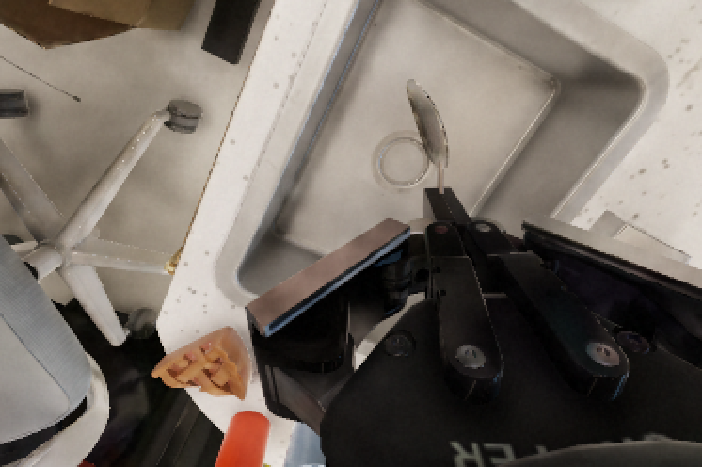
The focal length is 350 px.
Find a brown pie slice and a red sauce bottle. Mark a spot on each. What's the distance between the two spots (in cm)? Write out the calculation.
Brown pie slice: at (192, 368), depth ~ 24.2 cm
Red sauce bottle: at (247, 458), depth ~ 24.7 cm
Offset in the image plane ~ 7.6 cm
Depth offset = 24.7 - 24.2 = 0.5 cm
Total distance = sqrt(offset in the image plane**2 + depth offset**2) = sqrt(7.6**2 + 0.5**2) = 7.6 cm
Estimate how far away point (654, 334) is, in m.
0.088
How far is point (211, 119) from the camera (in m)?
0.760
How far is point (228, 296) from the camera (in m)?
0.240
